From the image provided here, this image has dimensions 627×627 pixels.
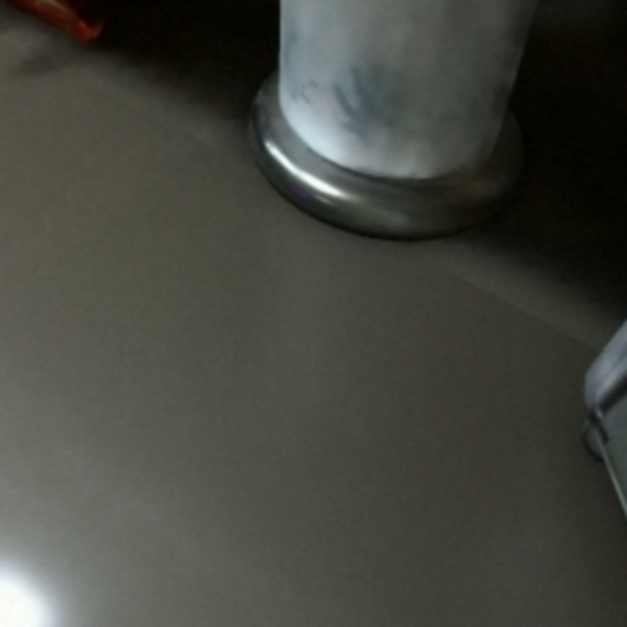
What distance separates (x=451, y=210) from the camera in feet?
1.121

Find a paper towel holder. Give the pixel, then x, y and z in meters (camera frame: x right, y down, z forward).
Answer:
(445,214), at (0.067, -0.049, 0.341)

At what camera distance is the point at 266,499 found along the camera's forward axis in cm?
27.2

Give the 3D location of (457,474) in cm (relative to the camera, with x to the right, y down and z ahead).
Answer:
(6.0, 6.9, 28.1)

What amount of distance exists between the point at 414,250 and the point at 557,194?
3.93 inches

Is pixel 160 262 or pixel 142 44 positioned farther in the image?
pixel 142 44

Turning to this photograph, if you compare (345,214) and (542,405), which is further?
(345,214)

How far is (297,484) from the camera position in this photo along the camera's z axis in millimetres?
276

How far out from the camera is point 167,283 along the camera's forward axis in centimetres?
32.6

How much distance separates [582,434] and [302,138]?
20.2 cm

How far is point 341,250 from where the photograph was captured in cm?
34.3

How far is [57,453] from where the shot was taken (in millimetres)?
275

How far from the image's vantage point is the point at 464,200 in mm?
344

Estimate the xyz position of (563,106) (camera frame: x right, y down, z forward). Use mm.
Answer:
(166, -133, 418)

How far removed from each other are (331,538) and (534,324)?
14.3cm

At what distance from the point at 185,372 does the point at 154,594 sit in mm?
99

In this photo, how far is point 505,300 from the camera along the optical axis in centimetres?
33.1

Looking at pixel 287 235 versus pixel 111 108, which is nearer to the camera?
pixel 287 235
